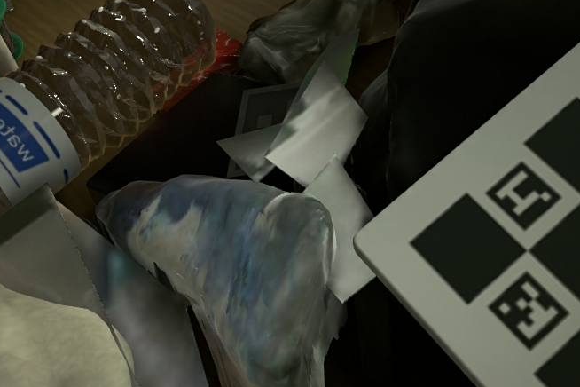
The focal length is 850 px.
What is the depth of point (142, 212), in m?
0.32
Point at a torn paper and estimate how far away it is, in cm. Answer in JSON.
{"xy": [312, 134], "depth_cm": 31.3}
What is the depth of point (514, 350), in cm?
19.4
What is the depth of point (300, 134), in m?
0.32
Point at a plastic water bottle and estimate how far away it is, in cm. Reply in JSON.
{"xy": [105, 86], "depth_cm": 39.3}
